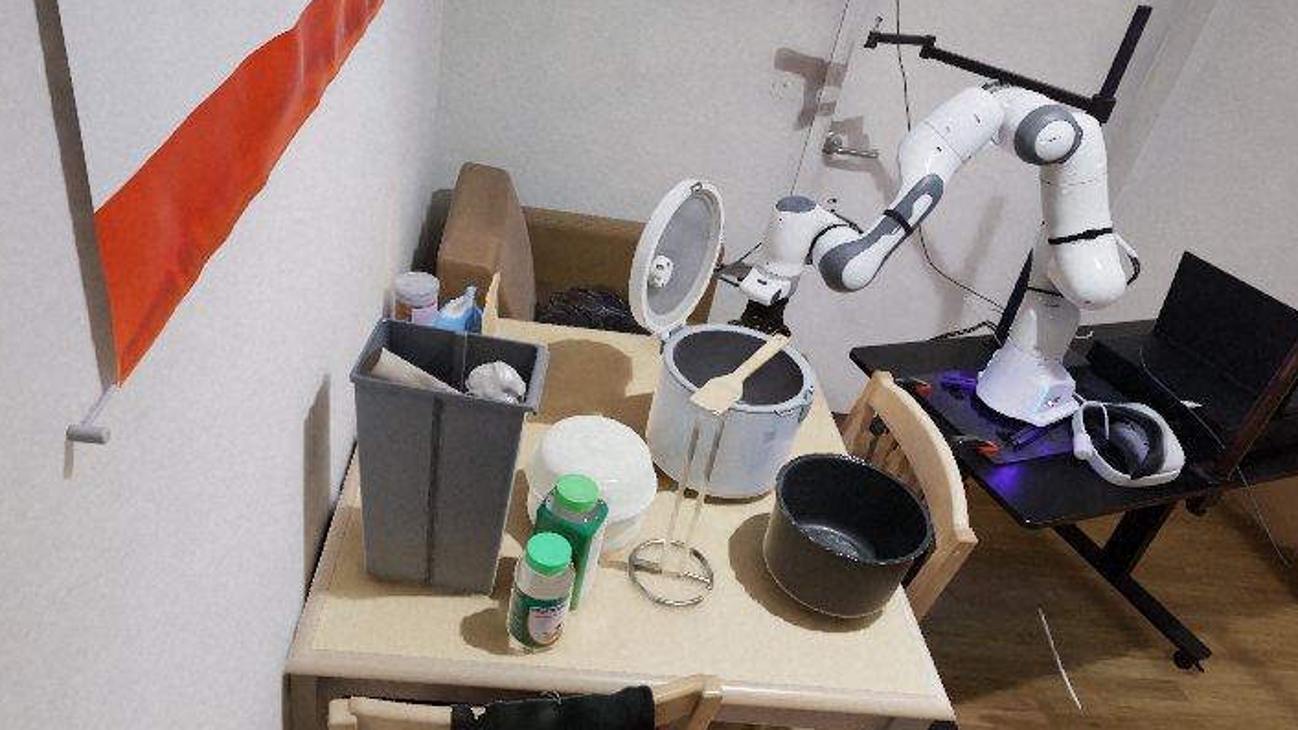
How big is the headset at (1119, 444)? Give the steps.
Real span ≈ 20.9 cm
Edge pixels: (1074, 442), (1182, 447)
Span in the image = √((1182 - 1074)² + (447 - 442)²) = 108 px
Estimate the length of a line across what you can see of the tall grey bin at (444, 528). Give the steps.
Real span ≈ 37.2 cm
Edge pixels: (411, 582), (455, 329)
Span in the image = √((455 - 411)² + (582 - 329)²) = 257 px
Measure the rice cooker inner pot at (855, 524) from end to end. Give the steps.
Real span ≈ 20.9 cm
Edge pixels: (774, 502), (908, 569)
Span in the image = √((908 - 774)² + (569 - 502)²) = 150 px
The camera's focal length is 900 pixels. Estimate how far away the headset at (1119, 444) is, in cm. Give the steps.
Depth = focal length × real span / span in the image = 900 × 20.9 / 108 = 174.2 cm
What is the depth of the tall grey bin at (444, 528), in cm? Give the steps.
Depth = focal length × real span / span in the image = 900 × 37.2 / 257 = 130.3 cm
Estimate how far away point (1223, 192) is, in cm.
262.4
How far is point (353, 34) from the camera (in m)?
1.129
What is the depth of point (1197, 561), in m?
2.833
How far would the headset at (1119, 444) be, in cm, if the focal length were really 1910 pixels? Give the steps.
Depth = focal length × real span / span in the image = 1910 × 20.9 / 108 = 369.6 cm
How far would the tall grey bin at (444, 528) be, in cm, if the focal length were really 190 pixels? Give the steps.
Depth = focal length × real span / span in the image = 190 × 37.2 / 257 = 27.5 cm
